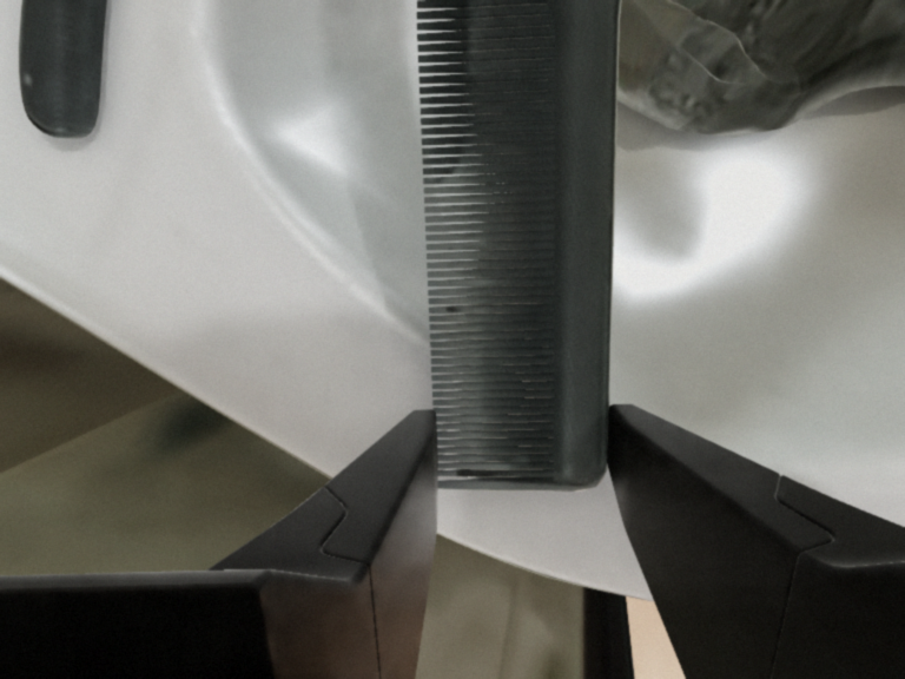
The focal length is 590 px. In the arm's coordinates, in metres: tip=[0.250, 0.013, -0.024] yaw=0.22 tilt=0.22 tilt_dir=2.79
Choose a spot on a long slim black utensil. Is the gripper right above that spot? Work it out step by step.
Long slim black utensil: at (57, 99)
Where the gripper would land: (522, 389)
Offset right in the image: about -0.096 m
Offset up in the image: about 0.064 m
Image right, in the arm's axes = (cos(yaw), sin(yaw)) = (cos(0.22), sin(0.22)) = (0.976, 0.218)
Image up, in the arm's axes = (-sin(yaw), cos(yaw)) = (-0.218, 0.976)
Move = offset right * image right + offset up * image up = -0.096 * (0.976, 0.218) + 0.064 * (-0.218, 0.976) = (-0.108, 0.042) m
Goal = tip + move = (0.250, 0.013) + (-0.108, 0.042) = (0.142, 0.055) m
Length of the move = sqrt((-0.108)^2 + 0.042^2) = 0.116 m
Lined up (within 0.02 m)? 0.116 >= 0.02, so no
